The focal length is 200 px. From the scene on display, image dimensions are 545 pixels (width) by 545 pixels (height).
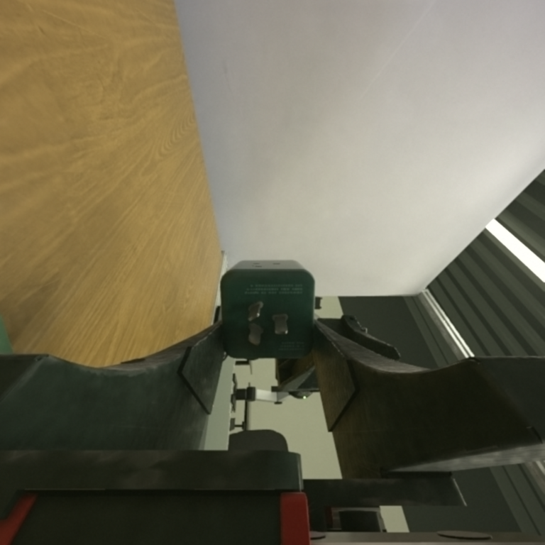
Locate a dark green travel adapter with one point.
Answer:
(258, 307)

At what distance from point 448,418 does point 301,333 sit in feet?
0.29

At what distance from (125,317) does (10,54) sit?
190 mm

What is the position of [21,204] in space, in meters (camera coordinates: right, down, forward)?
(-0.143, -0.039, 0.116)

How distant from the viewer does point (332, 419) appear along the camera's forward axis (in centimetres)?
9.6

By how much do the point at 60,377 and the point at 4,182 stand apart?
146 mm

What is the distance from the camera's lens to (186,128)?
373 mm

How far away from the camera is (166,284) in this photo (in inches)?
11.56

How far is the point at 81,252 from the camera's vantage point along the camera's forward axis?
155 millimetres

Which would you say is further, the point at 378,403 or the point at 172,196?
the point at 172,196

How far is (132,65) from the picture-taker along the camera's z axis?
215mm

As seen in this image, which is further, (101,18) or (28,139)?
(101,18)

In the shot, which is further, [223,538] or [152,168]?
[152,168]

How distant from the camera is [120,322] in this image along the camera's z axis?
19.9cm

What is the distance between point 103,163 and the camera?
0.578 feet

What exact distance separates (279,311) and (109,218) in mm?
179

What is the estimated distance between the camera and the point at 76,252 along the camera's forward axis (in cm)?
15.1

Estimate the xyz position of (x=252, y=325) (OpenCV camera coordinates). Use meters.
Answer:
(-0.012, 0.031, 0.121)
